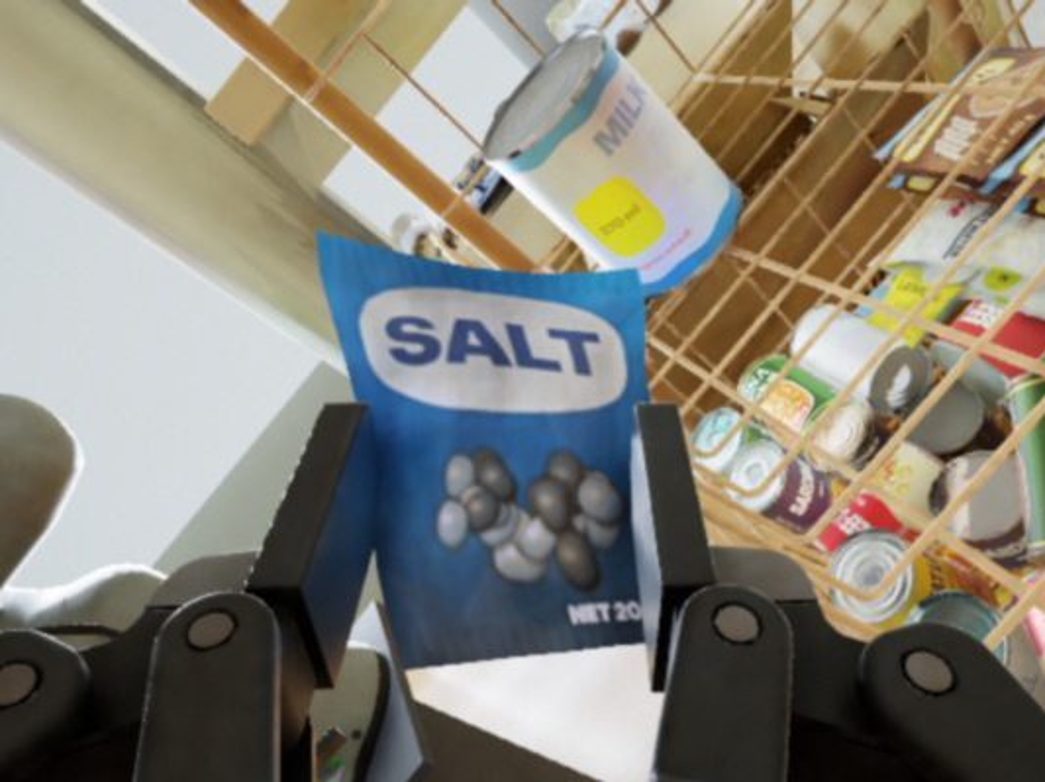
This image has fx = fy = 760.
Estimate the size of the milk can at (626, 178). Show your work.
Physical size: about 12.4 cm
Edge pixels: (525, 77), (711, 263)
Size in the image = sqrt((711 - 525)^2 + (263 - 77)^2) = 263 px
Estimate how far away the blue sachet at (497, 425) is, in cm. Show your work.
Physical size: about 7.2 cm
Edge pixels: (480, 268), (523, 656)
Size in the image = sqrt((523 - 480)^2 + (656 - 268)^2) = 390 px
Distance from the camera = focal length * physical size / size in the image = 760 * 7.2 / 390 = 14.0 cm
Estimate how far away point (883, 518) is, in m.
0.467
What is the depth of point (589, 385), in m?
0.134
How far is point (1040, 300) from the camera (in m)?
0.433
